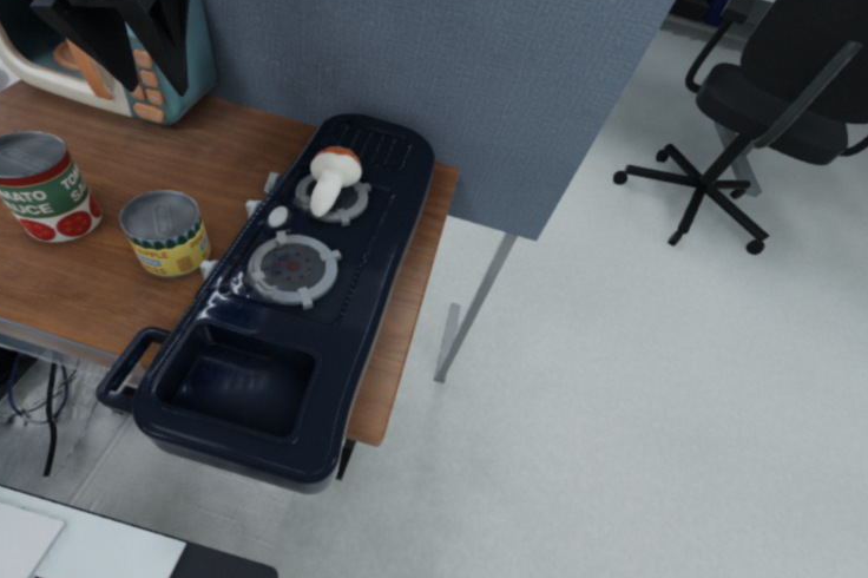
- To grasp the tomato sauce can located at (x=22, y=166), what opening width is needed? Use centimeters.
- 7.3 cm.
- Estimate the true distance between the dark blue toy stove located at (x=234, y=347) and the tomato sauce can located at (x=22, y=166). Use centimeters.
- 24.9 cm.
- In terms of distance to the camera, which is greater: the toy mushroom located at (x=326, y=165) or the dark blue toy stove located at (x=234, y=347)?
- The toy mushroom.
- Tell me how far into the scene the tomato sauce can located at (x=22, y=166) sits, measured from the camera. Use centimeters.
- 38.1 cm.
